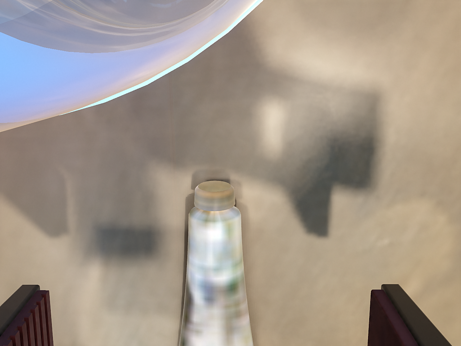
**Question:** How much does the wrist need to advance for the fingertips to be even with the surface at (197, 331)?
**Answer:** 3.7 centimetres.

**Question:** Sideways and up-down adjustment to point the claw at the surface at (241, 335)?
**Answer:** Translate 0.9 centimetres to the right and 3.1 centimetres down.

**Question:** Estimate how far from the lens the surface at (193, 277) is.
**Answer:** Close to 18.6 centimetres.

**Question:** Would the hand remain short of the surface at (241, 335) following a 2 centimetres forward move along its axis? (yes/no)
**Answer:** yes

